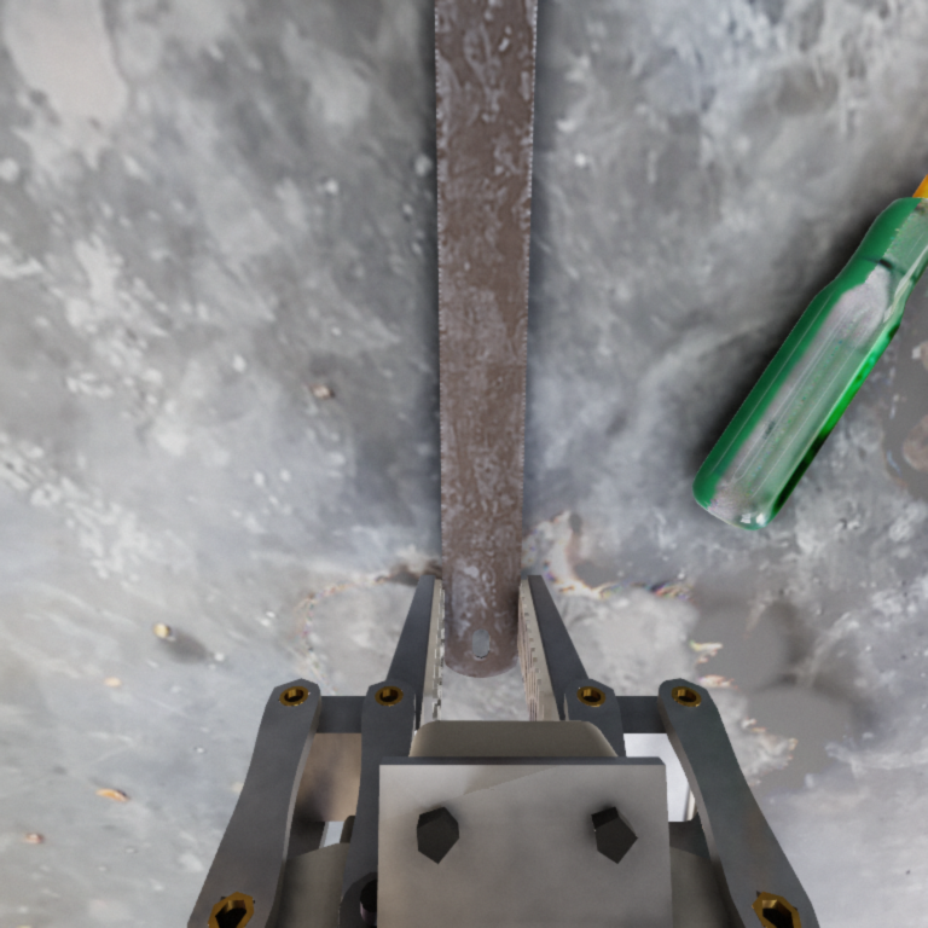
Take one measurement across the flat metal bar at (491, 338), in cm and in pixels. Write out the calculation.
Actual size ≈ 2.4 cm
Opposite edges: (439, 338), (526, 338)
Size in pixels = 526 - 439 = 87 px
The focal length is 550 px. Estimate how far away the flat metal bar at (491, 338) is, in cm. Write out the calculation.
Depth = focal length × actual size / size in pixels = 550 × 2.4 / 87 = 15.2 cm
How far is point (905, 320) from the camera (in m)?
0.17
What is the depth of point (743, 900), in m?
0.08
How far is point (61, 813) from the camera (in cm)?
22.1
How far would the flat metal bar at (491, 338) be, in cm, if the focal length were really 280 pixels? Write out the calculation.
Depth = focal length × actual size / size in pixels = 280 × 2.4 / 87 = 7.7 cm
